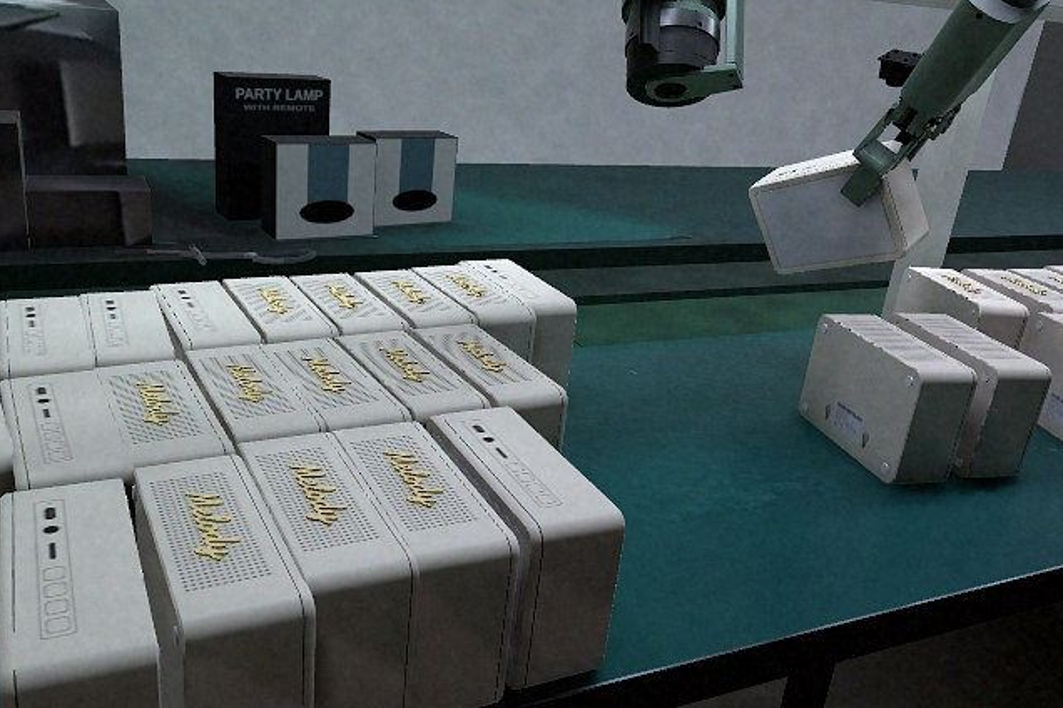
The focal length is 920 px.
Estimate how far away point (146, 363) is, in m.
0.580
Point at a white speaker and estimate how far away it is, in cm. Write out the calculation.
Pixel: (819, 237)
Edge pixels: (762, 232), (918, 194)
Size in pixels = √((918 − 762)² + (232 − 194)²) = 161 px
Physical size ≈ 14.8 cm
Depth = focal length × physical size / size in pixels = 920 × 14.8 / 161 = 84.6 cm
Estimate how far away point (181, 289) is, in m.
0.716
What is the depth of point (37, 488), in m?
0.440
